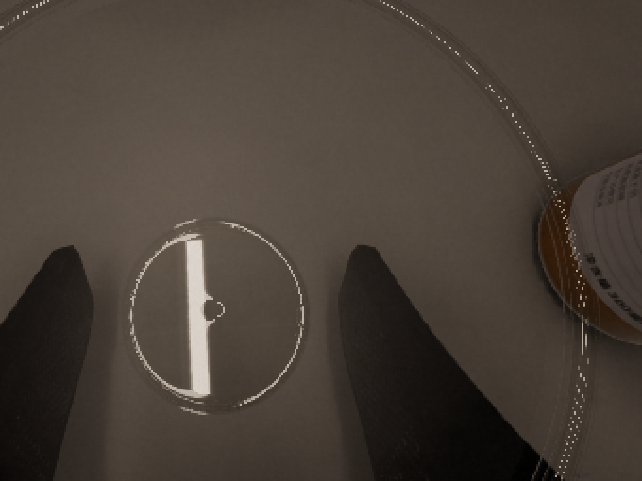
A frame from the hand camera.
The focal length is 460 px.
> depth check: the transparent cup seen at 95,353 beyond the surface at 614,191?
no
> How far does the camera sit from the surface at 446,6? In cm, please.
17.4 cm
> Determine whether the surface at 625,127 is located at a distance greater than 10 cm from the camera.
yes
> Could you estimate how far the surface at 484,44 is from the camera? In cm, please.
17.3 cm
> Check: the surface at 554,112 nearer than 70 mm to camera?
no
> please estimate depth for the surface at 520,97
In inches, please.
6.7 in
